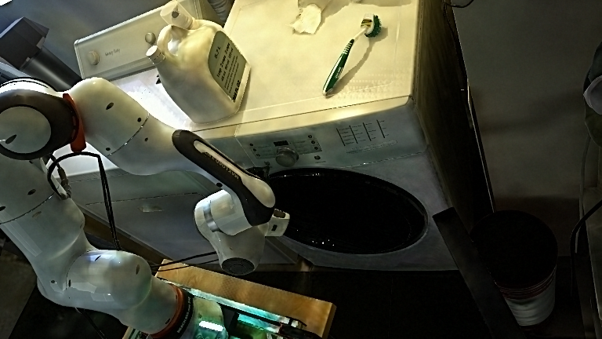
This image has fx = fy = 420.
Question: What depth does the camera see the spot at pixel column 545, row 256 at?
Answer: Depth: 109.3 cm.

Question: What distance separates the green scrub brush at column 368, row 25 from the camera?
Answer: The green scrub brush at column 368, row 25 sits about 105.5 cm away.

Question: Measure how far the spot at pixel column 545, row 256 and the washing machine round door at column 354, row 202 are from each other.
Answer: I get 51.4 cm.

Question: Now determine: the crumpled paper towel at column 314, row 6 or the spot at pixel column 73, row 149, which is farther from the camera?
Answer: It's the crumpled paper towel at column 314, row 6.

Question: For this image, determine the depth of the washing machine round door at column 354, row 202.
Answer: Maybe 116.5 cm.

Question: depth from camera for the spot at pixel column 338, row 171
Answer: About 110.0 cm from the camera.

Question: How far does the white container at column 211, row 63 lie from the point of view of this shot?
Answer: Approximately 107.8 cm.

